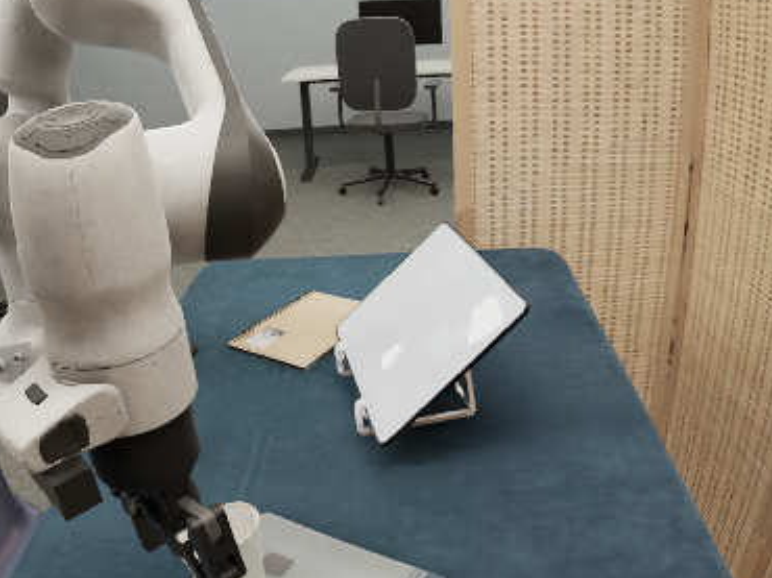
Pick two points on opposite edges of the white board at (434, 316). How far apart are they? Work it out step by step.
Real span ≈ 22.0 cm
Edge pixels: (359, 392), (489, 263)
Apparent span = √((489 - 359)² + (392 - 263)²) = 183 px
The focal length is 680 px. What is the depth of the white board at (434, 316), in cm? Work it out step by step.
Depth = focal length × real span / apparent span = 680 × 22.0 / 183 = 81.7 cm
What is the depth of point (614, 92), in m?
1.274
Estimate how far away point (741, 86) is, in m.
1.113
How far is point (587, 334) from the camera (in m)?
1.013
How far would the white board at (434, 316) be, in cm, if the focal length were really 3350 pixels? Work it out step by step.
Depth = focal length × real span / apparent span = 3350 × 22.0 / 183 = 402.7 cm
